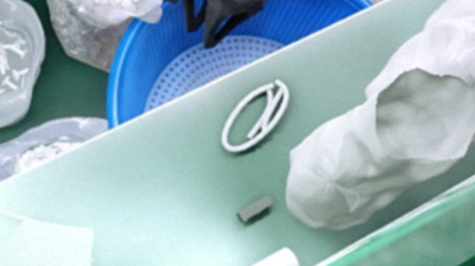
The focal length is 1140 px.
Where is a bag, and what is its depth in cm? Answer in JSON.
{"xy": [367, 178], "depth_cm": 94.3}
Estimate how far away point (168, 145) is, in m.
1.087
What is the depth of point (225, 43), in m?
1.530
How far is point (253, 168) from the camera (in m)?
1.102
